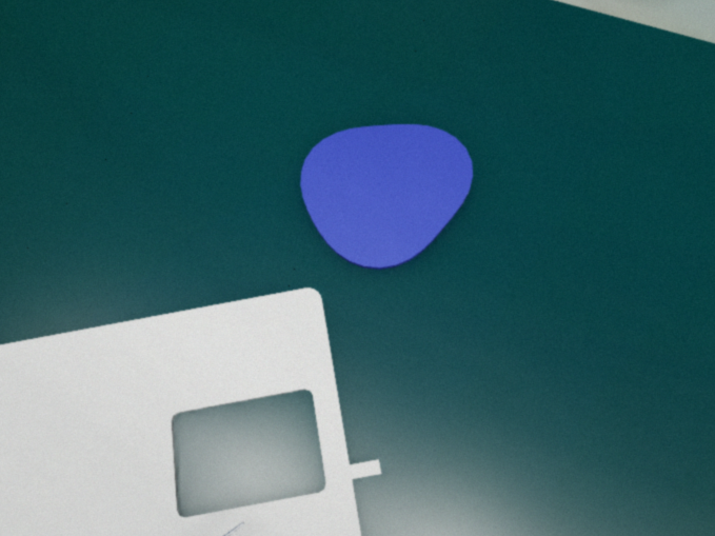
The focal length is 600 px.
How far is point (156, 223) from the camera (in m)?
0.13
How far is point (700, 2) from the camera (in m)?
0.14
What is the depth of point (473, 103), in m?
0.14
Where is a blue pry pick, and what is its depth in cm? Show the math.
Position in the image: (405, 183)
Endpoints: (304, 202), (468, 191)
Size in the image = √((468 - 304)² + (202 - 191)²) = 164 px
Real size ≈ 3.6 cm
Depth = focal length × real size / size in the image = 600 × 3.6 / 164 = 13.2 cm
